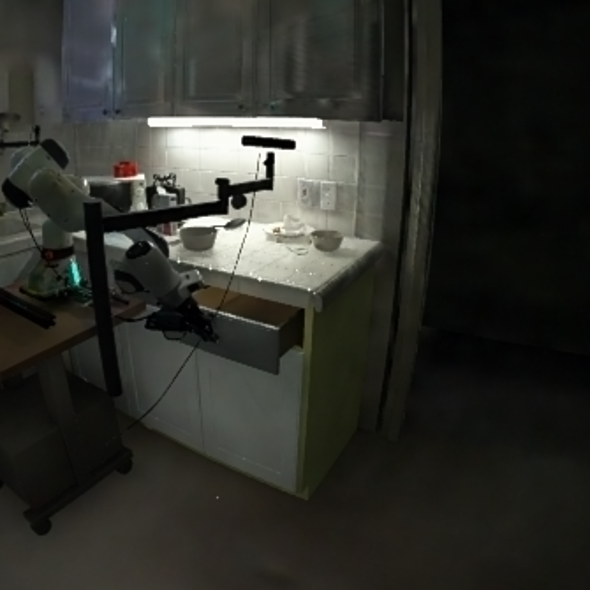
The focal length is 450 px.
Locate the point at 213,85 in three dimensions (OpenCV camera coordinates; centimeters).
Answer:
(-30.0, -77.7, 150.9)

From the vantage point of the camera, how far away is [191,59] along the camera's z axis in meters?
1.514

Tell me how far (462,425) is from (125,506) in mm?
1591

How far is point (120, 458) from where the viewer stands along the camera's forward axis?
163.7 cm

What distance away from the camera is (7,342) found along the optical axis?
112.9cm

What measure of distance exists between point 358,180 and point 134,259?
101.1 cm

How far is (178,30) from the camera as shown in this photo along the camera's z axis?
1.495 meters

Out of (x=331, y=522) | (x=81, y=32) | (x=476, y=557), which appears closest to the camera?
(x=476, y=557)

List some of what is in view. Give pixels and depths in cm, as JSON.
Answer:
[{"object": "cabinet door", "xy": [199, 44], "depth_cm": 147.5}]

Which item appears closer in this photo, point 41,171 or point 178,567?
point 41,171

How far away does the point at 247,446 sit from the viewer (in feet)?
5.212

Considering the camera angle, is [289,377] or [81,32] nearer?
[289,377]

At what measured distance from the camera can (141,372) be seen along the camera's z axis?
1.748 m

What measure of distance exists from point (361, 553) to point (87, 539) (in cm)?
98.1

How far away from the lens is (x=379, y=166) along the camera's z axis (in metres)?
1.646

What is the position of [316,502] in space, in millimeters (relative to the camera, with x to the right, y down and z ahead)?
(91, 830, 1649)

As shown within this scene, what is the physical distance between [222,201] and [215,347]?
1.485 ft

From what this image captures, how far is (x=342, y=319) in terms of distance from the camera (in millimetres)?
1539
